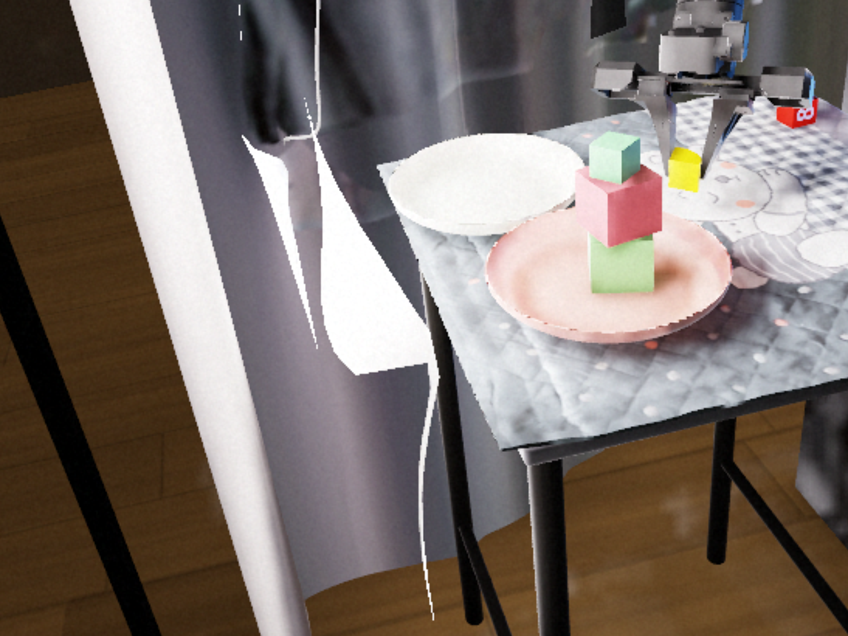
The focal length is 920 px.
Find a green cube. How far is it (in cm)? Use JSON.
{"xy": [630, 262], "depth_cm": 74.6}
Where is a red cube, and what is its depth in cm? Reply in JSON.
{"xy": [619, 210], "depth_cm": 71.9}
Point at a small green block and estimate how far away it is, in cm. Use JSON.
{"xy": [614, 160], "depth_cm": 71.1}
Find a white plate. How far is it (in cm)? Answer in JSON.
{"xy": [467, 193], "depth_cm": 95.3}
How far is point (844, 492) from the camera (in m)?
1.385
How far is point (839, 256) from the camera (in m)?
0.774
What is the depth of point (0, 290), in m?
0.411
